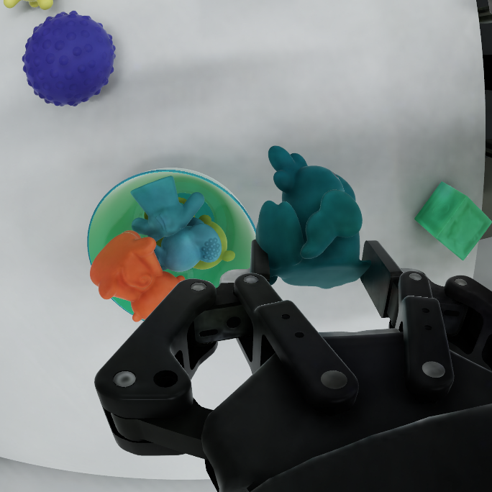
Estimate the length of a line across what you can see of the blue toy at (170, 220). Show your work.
Physical span ≈ 8.2 cm
Edge pixels: (155, 180), (189, 268)
Span in pixels = √((189 − 155)² + (268 − 180)²) = 94 px
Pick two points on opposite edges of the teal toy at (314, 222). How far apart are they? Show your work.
Physical span ≈ 5.9 cm
Edge pixels: (310, 286), (318, 166)
Span in pixels = √((318 − 310)² + (286 − 166)²) = 120 px
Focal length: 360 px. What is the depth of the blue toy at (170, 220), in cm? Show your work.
Distance from the camera = focal length × physical span ÷ span in pixels = 360 × 8.2 ÷ 94 = 31.4 cm
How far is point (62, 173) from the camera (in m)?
0.34
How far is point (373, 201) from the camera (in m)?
0.37
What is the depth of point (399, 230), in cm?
38.1
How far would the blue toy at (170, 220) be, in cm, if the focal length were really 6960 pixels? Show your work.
Distance from the camera = focal length × physical span ÷ span in pixels = 6960 × 8.2 ÷ 94 = 607.1 cm
